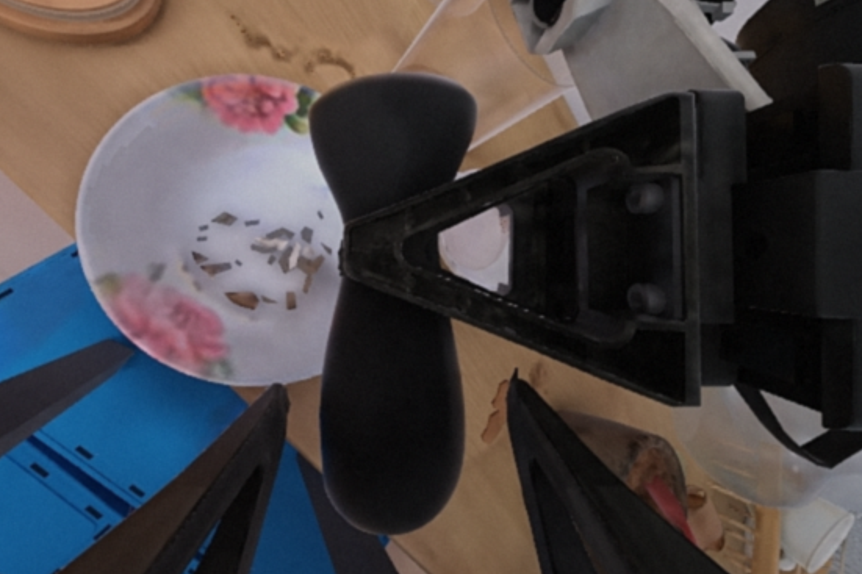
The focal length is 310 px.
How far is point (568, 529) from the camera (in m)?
0.075
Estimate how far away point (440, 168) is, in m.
0.083
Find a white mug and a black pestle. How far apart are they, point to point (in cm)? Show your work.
White mug: pixel (809, 532), depth: about 42.8 cm
Black pestle: pixel (373, 351), depth: about 7.8 cm
Offset across the image: about 67.4 cm
Depth offset = 42.8 - 7.8 = 35.0 cm
Total distance = sqrt(offset across the image^2 + depth offset^2) = sqrt(67.4^2 + 35.0^2) = 75.9 cm
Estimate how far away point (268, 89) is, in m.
0.209
